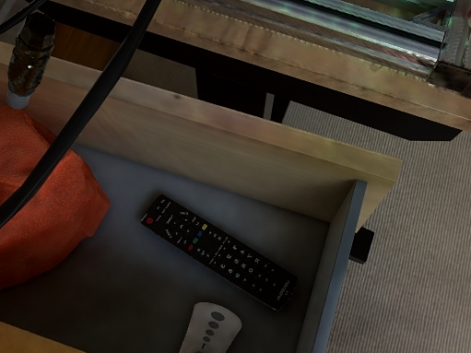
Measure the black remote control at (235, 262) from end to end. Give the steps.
True size: about 20.8 cm
Opposite edges: (148, 208), (290, 296)
Size in pixels = sqrt((290 - 148)^2 + (296 - 208)^2) = 167 px
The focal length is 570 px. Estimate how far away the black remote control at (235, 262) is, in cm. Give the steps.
Distance = focal length * true size / size in pixels = 570 * 20.8 / 167 = 71.0 cm
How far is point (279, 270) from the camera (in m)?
0.698
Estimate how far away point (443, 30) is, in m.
0.588
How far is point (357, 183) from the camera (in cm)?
60.5
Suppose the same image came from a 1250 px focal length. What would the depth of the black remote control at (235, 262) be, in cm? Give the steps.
Distance = focal length * true size / size in pixels = 1250 * 20.8 / 167 = 155.7 cm
